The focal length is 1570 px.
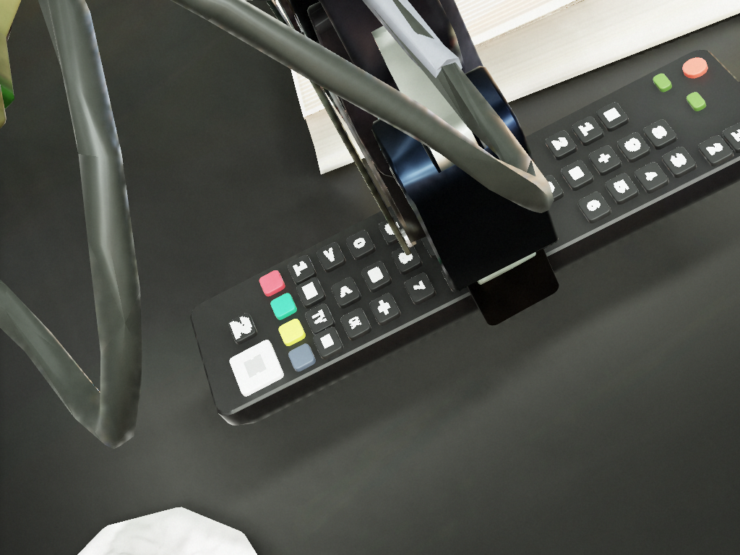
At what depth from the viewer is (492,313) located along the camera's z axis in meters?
0.41

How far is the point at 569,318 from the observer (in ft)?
1.60

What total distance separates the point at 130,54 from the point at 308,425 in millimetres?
225

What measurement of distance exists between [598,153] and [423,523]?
0.12 meters

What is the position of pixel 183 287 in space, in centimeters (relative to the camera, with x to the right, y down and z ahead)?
(-6.7, 0.4, 55.9)

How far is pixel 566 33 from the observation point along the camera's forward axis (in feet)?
1.74

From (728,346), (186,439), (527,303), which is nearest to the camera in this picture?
(527,303)

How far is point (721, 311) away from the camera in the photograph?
1.537 feet

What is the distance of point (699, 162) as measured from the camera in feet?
1.34

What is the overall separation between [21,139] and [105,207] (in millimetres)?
490

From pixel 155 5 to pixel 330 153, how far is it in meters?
0.16

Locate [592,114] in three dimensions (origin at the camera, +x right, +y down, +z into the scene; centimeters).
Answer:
(6.1, -4.5, 43.3)

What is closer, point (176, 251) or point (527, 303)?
point (527, 303)

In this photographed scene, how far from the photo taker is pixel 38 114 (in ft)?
2.15

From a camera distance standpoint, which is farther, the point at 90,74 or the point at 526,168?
the point at 526,168

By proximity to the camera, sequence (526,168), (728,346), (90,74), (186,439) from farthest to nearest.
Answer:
1. (186,439)
2. (728,346)
3. (526,168)
4. (90,74)

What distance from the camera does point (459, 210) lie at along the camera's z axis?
1.073 ft

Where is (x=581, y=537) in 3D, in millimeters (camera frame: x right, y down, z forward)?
(59, 73, 439)

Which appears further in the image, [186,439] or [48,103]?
[48,103]

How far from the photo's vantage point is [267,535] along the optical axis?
0.48 meters

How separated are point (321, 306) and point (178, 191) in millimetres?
183

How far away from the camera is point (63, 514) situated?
51.4 cm

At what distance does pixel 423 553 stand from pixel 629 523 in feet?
0.20
